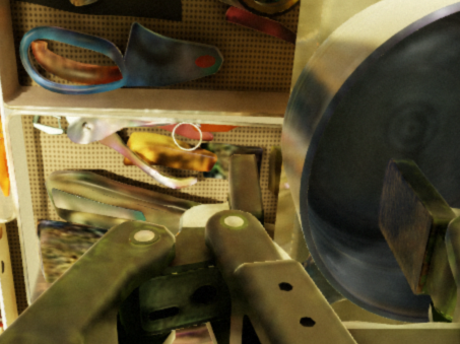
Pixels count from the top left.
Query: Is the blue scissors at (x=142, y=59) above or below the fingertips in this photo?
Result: Above
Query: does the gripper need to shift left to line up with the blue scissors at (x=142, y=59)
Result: Yes
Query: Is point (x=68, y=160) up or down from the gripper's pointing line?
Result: Down
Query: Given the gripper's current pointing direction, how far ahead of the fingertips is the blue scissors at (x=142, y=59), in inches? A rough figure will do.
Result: 8 inches
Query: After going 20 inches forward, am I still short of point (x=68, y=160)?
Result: No
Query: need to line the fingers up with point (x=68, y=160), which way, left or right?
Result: Left
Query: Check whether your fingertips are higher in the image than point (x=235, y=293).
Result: Yes
